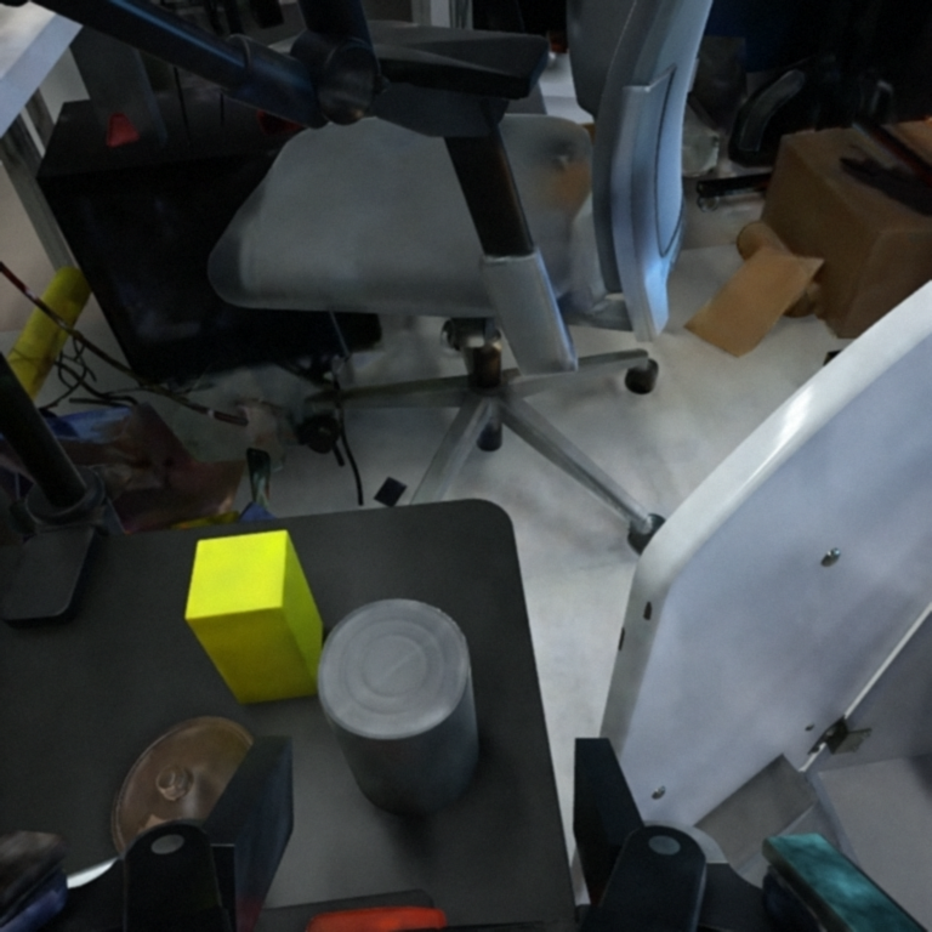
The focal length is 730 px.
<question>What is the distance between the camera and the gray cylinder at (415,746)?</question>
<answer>7.7 inches</answer>
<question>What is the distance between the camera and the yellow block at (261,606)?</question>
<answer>8.8 inches</answer>
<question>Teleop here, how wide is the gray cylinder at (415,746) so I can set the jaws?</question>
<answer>1.6 inches</answer>
